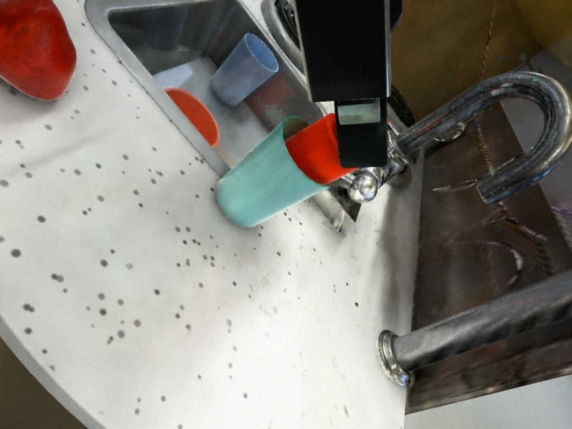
**What's the depth of the teal cup @ 263,186 in this frame?
A. 25 cm
B. 42 cm**
A

**is the camera less than 20 cm away from the faucet @ 457,111
A. No
B. Yes**
A

**please estimate depth for the blue cup @ 258,68
A. 21 cm
B. 44 cm
C. 10 cm**
B

**Checking: how far is pixel 424,317 from my camera right now?
A. 86 cm
B. 40 cm
C. 18 cm**
B

**Estimate, in the real 3D scene, the distance from the faucet @ 457,111 to the blue cup @ 258,68.
A. 87 cm
B. 42 cm
C. 20 cm
D. 182 cm**
C

**Pixel 533,217 is how far from the camera?
A. 22 cm
B. 41 cm
C. 12 cm
D. 76 cm**
B

**Roughly how far is pixel 424,317 from the teal cup @ 263,186 in the actual scene?
A. 23 cm
B. 12 cm**
A

**What's the camera depth reading for pixel 563,82?
A. 55 cm
B. 244 cm
C. 26 cm
D. 116 cm**
A

